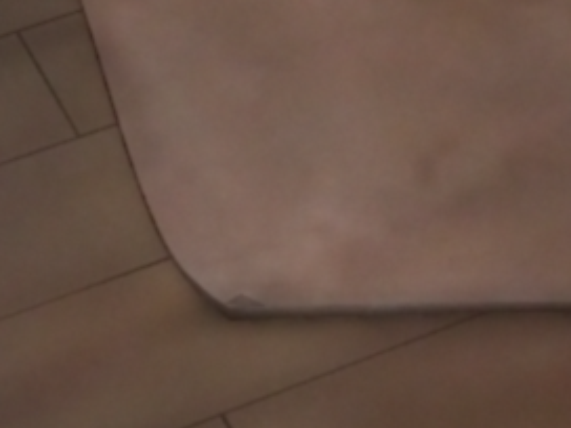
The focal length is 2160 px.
The range from the camera to the surface at x=271, y=194 is 1.85 m.
The z-distance from the camera to the surface at x=19, y=319 is 1.78 m.
The camera is separated from the surface at x=443, y=162 by 1.85 m.
From the viewpoint of this photo, the surface at x=431, y=43 is 1.99 m away.
Of the surface at x=112, y=19 and the surface at x=273, y=275, the one with the larger depth is the surface at x=112, y=19.
The distance separating the surface at x=273, y=275 and the surface at x=19, y=319 is roughly 0.21 m.
